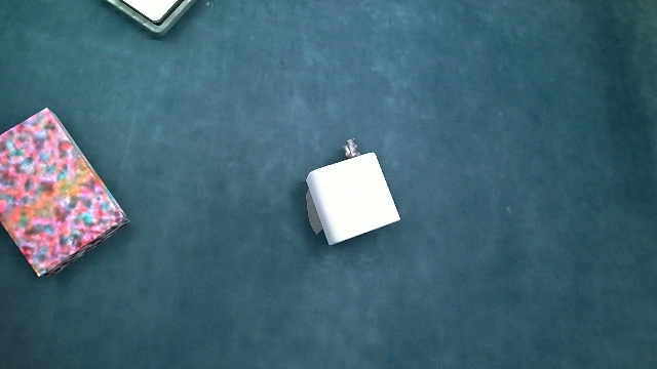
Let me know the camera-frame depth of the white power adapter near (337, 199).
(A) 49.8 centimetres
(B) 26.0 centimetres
B
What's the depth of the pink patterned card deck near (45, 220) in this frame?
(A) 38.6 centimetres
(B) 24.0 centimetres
B
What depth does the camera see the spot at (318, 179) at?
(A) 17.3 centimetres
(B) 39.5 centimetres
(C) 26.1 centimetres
C
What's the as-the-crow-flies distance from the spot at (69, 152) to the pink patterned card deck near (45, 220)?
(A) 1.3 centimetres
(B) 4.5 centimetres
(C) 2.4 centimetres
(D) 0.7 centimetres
B
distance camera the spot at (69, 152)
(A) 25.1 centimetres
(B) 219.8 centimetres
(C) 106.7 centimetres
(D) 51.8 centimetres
A
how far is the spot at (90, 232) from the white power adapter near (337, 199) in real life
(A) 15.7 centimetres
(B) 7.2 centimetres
A
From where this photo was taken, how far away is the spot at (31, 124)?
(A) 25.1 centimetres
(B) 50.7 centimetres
A
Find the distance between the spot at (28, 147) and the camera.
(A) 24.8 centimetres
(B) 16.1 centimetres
A
